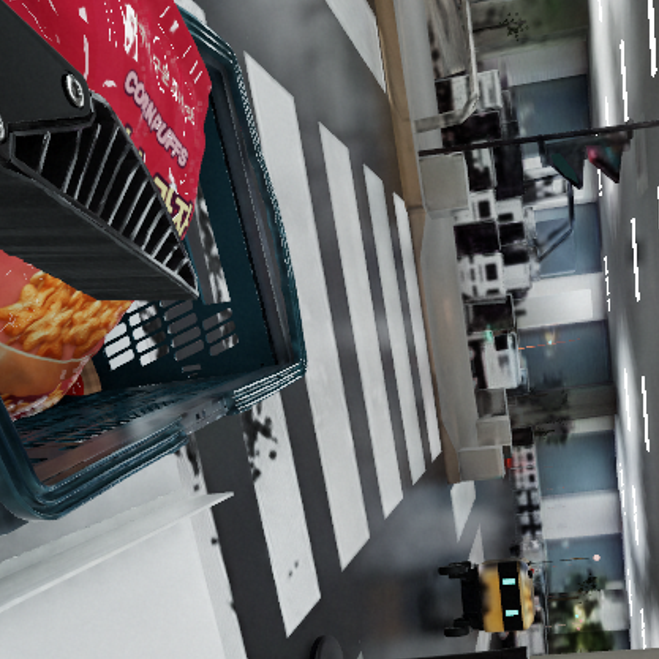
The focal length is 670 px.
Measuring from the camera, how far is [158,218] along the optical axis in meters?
0.17

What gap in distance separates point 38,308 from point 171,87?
0.12m

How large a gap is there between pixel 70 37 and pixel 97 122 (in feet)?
0.55

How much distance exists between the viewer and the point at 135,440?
296 mm

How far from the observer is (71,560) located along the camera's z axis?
1.438 feet

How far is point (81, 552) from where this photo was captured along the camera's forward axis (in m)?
0.46

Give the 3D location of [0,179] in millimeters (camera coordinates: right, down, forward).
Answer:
(-49, -19, 131)

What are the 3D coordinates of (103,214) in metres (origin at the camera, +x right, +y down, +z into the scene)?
(-0.040, -0.018, 0.152)

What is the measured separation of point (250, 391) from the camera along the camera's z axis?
421 millimetres

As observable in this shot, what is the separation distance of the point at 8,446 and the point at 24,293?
0.359 feet

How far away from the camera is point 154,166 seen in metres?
0.38

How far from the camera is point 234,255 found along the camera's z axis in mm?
506

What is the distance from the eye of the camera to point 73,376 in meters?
0.40

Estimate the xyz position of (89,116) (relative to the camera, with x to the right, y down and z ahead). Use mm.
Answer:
(-41, -34, 151)

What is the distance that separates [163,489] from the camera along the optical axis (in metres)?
0.60

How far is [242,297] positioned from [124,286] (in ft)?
1.09
